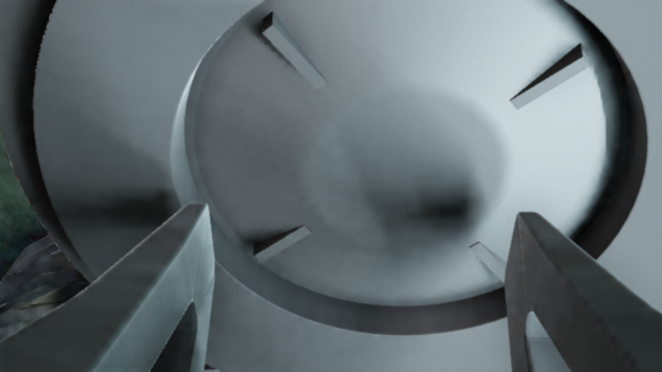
What's the distance to point <566, 16> from the camera position?
A) 0.068 metres B) 0.108 metres C) 0.173 metres
B) 0.108 metres
Give me the depth of point <173, 3>.
A) 0.160 metres B) 0.102 metres
B) 0.102 metres
If I drew a straight line from point <117, 10> to point <2, 255>, how long would it be?
A) 0.036 metres B) 0.089 metres C) 0.140 metres D) 0.056 metres
C) 0.140 metres
Compared with point <117, 10>, is point <2, 255> farther from the camera?
A) No B) Yes
B) Yes
What is the depth value of point <575, 102>?
A) 0.067 metres B) 0.023 metres C) 0.039 metres D) 0.115 metres
D) 0.115 metres
Tell me the distance between the camera and point <129, 282>.
A) 0.172 metres B) 0.340 metres C) 0.676 metres D) 0.086 metres
D) 0.086 metres
Estimate depth: point <595, 8>.
A) 0.100 metres B) 0.071 metres
A) 0.100 metres
